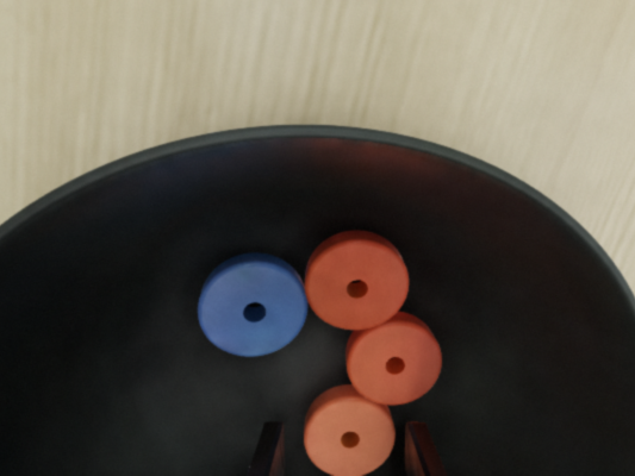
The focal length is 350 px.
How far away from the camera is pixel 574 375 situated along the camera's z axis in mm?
99

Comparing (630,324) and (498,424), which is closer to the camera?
(630,324)

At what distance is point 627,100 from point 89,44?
187 mm

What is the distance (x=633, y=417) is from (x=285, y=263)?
0.106 metres

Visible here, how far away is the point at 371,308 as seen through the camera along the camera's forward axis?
12.3 centimetres

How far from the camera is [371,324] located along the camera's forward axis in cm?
12.6

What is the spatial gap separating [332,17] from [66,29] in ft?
0.266

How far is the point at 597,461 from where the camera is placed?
96 millimetres

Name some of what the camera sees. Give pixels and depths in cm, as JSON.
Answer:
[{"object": "blue disc", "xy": [285, 317], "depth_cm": 12.3}, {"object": "red disc", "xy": [412, 354], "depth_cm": 13.0}]

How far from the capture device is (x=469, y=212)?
0.092m

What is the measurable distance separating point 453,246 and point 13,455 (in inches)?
5.46

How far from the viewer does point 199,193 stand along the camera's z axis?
0.096 m

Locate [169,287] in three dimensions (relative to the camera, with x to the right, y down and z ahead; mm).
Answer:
(-51, 17, 124)

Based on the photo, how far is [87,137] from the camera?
11.9cm

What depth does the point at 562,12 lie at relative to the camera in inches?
4.57

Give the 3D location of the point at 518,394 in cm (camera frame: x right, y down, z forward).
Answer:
(7.2, 5.6, 12.1)

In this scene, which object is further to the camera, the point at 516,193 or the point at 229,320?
the point at 229,320

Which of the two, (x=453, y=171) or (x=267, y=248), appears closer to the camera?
(x=453, y=171)
